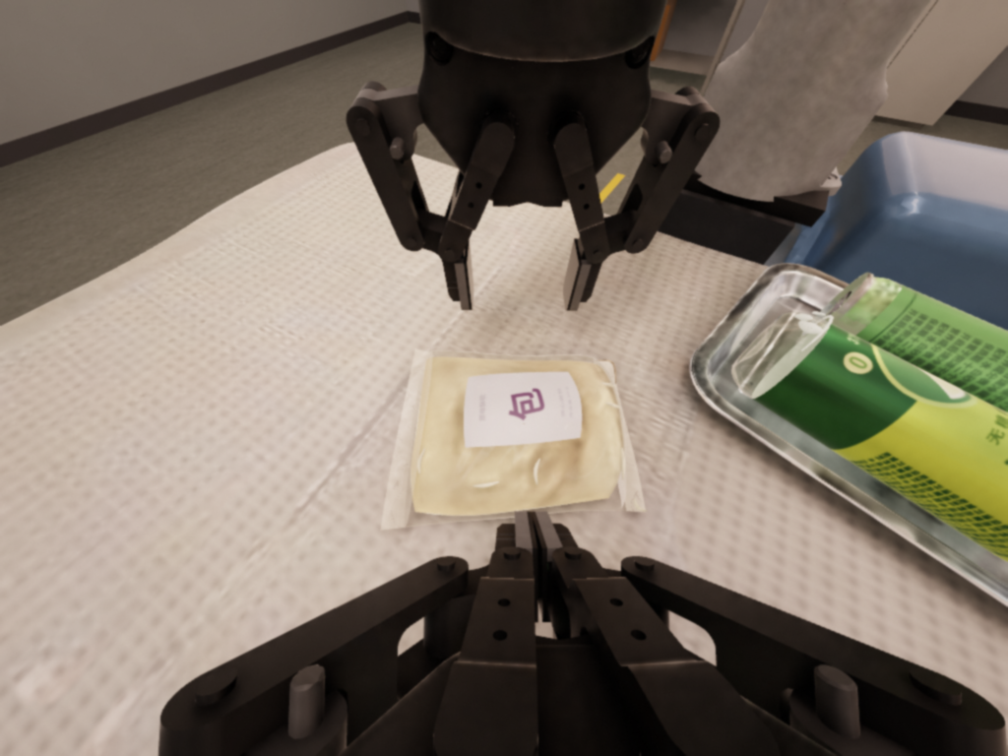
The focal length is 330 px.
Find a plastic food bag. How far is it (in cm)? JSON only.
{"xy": [499, 435], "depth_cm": 16.6}
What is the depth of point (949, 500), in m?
0.161
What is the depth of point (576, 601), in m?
0.071
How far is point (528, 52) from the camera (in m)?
0.086
